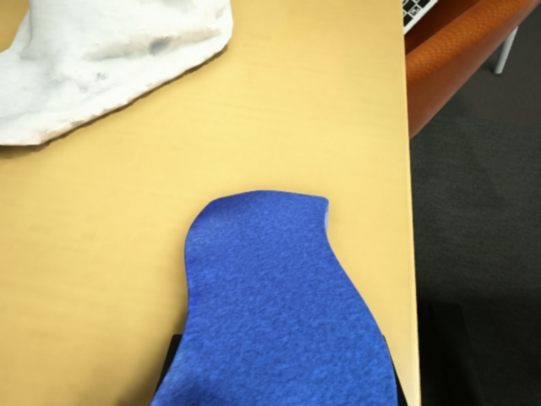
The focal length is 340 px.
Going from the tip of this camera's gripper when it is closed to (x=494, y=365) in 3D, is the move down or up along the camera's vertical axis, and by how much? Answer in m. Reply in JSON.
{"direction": "down", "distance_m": 0.340}

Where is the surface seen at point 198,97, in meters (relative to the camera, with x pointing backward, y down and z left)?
(-0.229, -0.071, 0.049)

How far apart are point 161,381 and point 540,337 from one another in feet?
3.50

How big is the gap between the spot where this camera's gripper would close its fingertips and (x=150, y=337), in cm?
6.5

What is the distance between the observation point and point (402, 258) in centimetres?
16.9

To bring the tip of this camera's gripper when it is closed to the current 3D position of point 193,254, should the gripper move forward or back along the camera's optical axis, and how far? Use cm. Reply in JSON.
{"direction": "forward", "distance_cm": 1.9}

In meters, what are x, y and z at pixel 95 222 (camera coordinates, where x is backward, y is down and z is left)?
(-0.182, 0.010, 0.093)

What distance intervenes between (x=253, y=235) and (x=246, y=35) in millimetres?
185

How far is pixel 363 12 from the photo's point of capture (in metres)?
0.28

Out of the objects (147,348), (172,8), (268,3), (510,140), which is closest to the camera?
(147,348)

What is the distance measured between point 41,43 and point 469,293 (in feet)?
3.35

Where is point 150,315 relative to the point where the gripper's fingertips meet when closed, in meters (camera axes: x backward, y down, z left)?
(-0.037, 0.002, 0.058)

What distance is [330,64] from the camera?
0.24 meters

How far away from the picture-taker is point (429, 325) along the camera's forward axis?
865 millimetres

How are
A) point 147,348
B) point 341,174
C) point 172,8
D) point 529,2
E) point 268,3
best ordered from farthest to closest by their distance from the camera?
point 529,2 > point 268,3 > point 172,8 > point 341,174 > point 147,348

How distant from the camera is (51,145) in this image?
20.9 centimetres

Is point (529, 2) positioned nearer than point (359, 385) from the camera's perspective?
No

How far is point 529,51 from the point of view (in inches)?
55.63

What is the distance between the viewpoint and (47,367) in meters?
0.15

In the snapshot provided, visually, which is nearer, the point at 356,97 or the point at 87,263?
the point at 87,263

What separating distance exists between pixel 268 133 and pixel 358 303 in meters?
0.13

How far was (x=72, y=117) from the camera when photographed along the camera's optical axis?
21.0cm

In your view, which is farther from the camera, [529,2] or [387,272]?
[529,2]

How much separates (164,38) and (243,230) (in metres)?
0.15

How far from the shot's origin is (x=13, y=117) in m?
0.20

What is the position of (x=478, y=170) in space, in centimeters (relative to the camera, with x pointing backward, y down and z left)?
(-110.8, -10.6, -67.6)

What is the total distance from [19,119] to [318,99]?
182 mm
